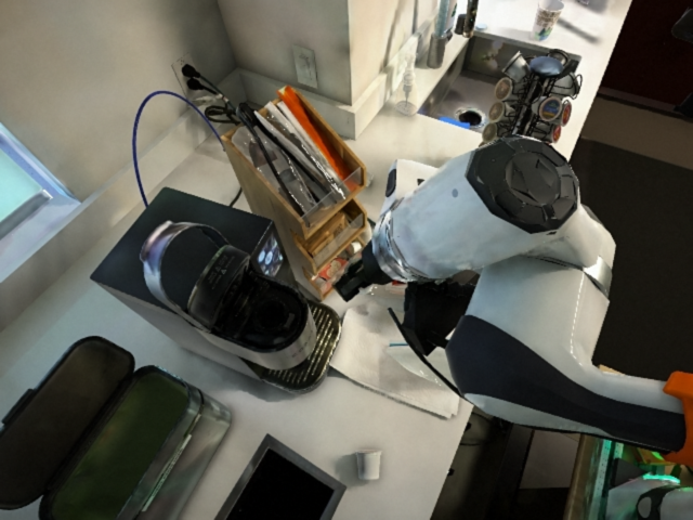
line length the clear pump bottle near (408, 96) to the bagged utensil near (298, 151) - 651 mm.
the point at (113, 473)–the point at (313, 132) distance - 685 mm.
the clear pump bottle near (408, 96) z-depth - 1182 mm.
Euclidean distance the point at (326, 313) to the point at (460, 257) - 593 mm.
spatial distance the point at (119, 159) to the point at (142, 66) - 245 mm.
